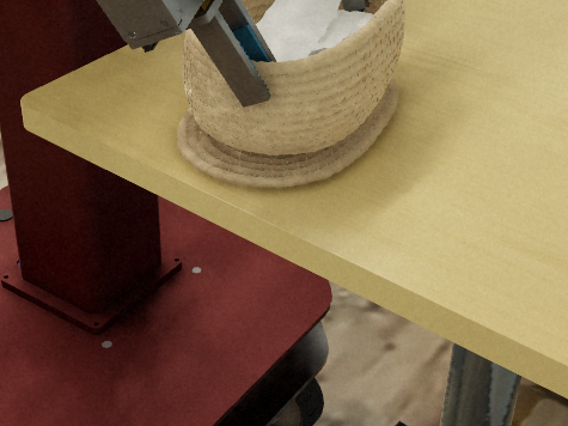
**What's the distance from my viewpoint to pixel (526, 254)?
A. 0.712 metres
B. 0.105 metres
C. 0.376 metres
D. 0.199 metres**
A

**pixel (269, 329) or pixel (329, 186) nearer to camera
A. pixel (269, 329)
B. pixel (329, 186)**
B

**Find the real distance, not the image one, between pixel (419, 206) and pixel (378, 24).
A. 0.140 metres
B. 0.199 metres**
A

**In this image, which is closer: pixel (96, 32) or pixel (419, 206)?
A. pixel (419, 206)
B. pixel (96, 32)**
A

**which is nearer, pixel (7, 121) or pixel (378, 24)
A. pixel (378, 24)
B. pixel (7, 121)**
A

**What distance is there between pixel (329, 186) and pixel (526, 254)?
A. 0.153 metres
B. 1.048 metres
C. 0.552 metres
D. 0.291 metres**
A

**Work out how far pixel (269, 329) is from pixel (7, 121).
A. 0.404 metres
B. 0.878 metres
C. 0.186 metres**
A

